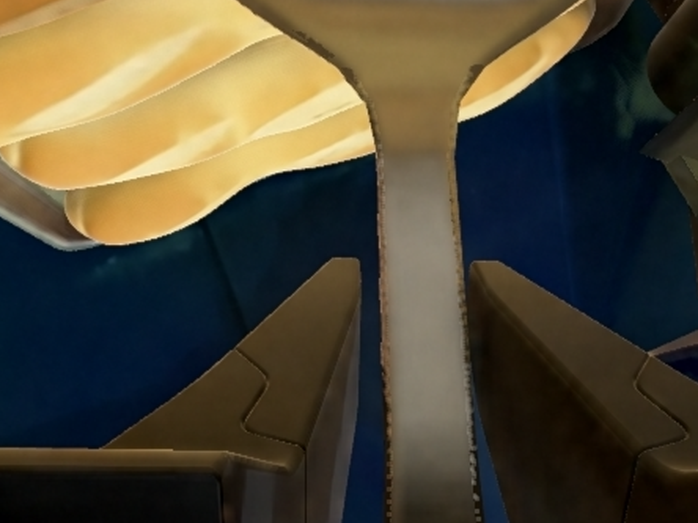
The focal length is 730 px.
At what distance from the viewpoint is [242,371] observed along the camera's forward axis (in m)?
0.070

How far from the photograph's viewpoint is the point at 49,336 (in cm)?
63.0

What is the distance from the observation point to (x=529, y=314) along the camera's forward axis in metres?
0.085

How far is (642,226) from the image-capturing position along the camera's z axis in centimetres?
61.4

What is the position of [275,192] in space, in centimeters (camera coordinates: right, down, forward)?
(-6.3, -6.3, 64.0)

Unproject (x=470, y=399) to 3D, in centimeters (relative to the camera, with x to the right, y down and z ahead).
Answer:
(1.5, 1.7, 9.3)

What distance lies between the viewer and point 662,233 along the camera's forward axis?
612 mm

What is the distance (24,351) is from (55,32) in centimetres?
42.4

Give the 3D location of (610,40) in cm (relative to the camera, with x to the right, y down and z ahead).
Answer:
(23.8, -20.3, 64.5)

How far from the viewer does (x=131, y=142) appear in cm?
36.1

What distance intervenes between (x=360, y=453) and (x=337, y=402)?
0.539 m

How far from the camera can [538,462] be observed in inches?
3.13

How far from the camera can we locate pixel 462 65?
0.372ft

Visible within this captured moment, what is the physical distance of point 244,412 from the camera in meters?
0.063
